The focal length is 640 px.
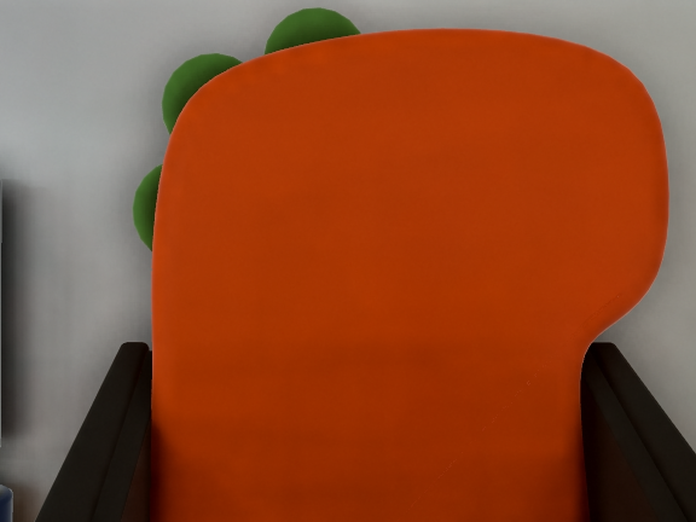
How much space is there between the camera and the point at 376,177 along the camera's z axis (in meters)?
0.082

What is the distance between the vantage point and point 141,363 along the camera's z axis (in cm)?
8.9

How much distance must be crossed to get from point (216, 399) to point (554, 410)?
0.144 ft

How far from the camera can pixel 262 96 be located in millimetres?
80

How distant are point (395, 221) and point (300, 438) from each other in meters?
0.030

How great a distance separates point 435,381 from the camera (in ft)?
0.274

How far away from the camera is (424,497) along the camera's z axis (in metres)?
0.084

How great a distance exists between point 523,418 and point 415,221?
2.9 centimetres

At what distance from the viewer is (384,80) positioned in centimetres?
8.1

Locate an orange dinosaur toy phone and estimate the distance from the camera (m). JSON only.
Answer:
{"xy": [498, 181], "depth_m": 0.083}

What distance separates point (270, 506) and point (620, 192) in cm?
6.1

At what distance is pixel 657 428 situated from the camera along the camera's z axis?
0.271 ft

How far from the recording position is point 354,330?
0.270 ft

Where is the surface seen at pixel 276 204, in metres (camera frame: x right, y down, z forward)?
(-0.009, -0.007, 0.081)

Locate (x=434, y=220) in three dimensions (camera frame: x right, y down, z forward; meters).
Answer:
(0.011, -0.005, 0.083)
